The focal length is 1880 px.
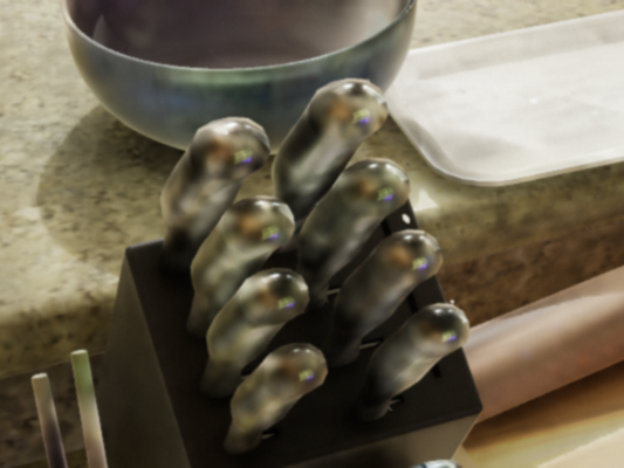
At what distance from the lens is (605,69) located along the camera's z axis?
3.575 ft

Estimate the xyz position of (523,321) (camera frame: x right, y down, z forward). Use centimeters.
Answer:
(10.7, 4.4, 94.9)

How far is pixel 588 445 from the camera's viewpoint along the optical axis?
0.936 m

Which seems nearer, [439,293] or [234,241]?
[234,241]

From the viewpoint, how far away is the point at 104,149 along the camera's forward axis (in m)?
1.040

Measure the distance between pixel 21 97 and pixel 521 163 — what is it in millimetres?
298

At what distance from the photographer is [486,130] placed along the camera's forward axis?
1.036 metres

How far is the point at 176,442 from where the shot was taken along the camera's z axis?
2.473ft

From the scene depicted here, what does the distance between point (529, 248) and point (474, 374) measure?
0.465 feet

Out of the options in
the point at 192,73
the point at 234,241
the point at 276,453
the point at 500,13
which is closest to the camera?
the point at 234,241

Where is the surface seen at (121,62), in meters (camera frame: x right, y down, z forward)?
(-0.099, -0.089, 0.972)

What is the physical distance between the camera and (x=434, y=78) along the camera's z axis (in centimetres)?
108.7

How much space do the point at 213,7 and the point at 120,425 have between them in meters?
0.343

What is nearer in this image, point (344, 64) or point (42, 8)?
point (344, 64)

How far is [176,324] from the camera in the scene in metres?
0.756

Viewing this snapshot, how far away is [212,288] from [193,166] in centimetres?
5.3

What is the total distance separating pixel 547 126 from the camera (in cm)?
103.7
